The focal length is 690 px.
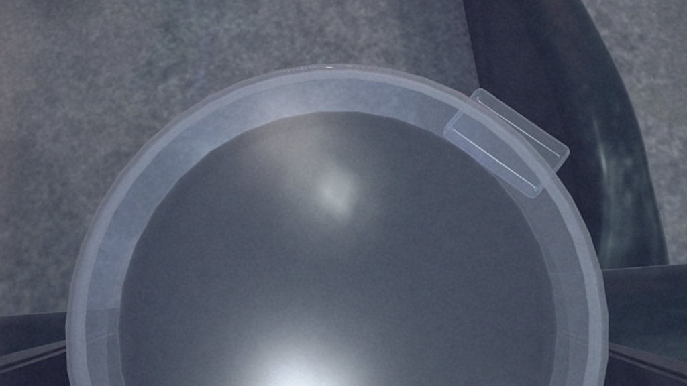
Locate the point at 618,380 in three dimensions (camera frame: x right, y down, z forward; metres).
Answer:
(0.036, 0.025, 0.090)

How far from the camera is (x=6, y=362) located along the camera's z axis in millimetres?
84

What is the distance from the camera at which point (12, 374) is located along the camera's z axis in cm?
8.2

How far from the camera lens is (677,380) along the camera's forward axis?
0.075 meters

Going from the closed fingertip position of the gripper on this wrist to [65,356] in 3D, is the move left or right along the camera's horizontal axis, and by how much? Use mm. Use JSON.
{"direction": "left", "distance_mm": 37}

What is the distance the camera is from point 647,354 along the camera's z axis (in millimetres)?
90

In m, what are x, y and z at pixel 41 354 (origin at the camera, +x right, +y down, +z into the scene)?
(-0.040, 0.021, 0.091)

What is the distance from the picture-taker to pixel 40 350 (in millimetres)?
93

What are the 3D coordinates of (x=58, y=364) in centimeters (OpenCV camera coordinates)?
(-3.9, 2.3, 9.3)

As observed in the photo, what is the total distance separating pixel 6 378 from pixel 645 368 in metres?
0.076

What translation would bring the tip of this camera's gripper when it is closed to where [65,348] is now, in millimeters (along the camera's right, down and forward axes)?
(-38, -6, -23)

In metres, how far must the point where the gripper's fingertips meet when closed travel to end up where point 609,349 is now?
0.046

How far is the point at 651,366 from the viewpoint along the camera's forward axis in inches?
3.27

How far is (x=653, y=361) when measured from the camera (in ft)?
0.278

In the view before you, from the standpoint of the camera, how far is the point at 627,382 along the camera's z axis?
0.287 ft

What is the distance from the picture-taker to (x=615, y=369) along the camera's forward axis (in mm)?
91
